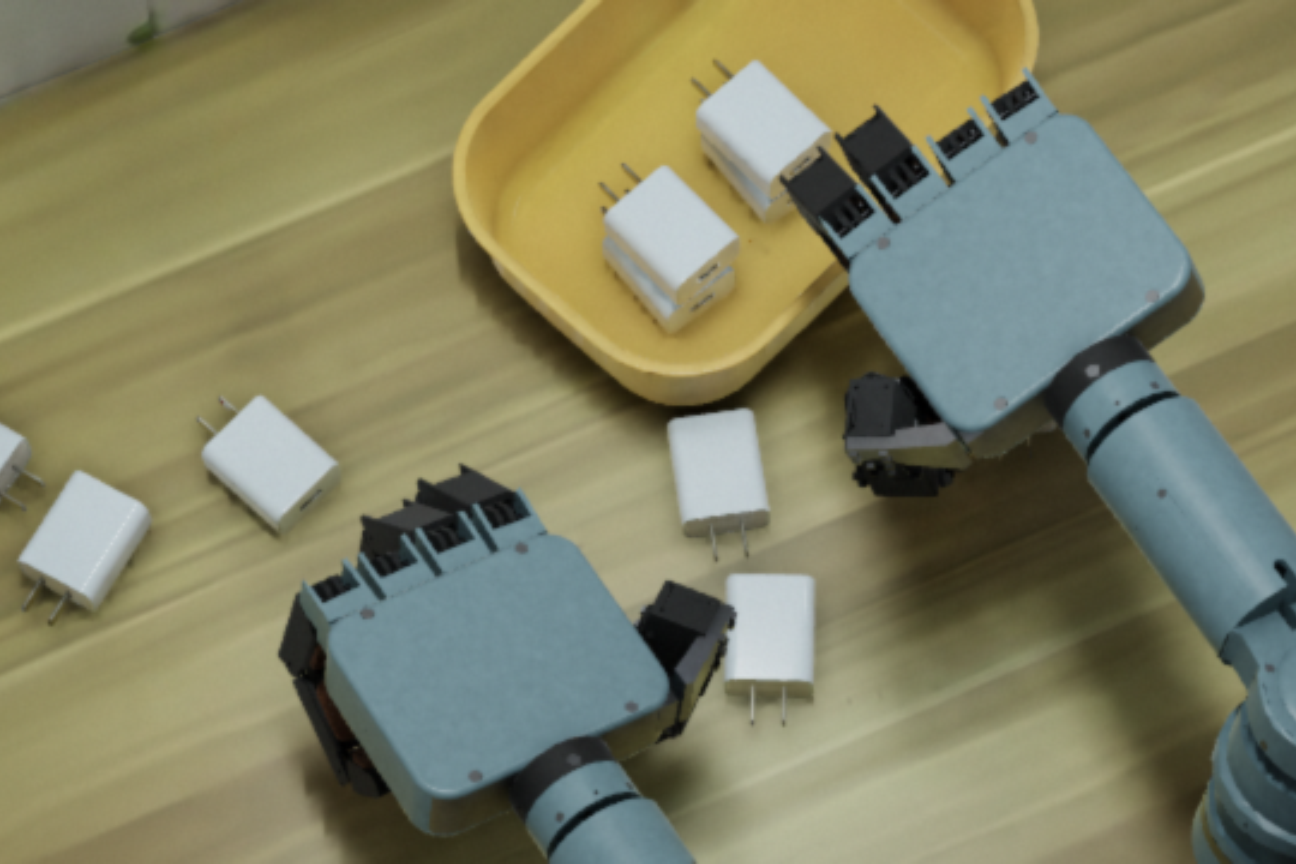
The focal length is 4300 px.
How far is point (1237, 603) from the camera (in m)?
1.495
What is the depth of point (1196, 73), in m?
1.860
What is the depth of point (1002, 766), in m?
1.748
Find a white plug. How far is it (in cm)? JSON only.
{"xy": [90, 567], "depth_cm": 176.9}
